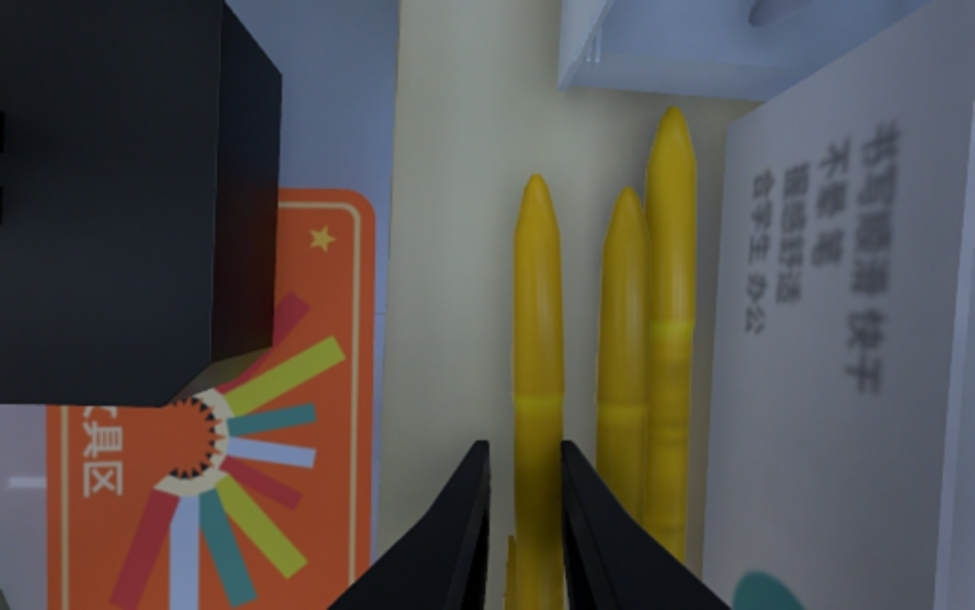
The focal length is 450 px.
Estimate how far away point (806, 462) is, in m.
0.084
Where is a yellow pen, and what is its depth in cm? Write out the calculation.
Position in the image: (532, 477)
Edge pixels: (512, 391), (565, 391)
Size in pixels = 565 - 512 = 53 px
Real size ≈ 1.2 cm
Depth = focal length * real size / size in pixels = 450 * 1.2 / 53 = 10.2 cm
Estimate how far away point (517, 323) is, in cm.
10.3
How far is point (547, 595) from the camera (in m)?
0.102
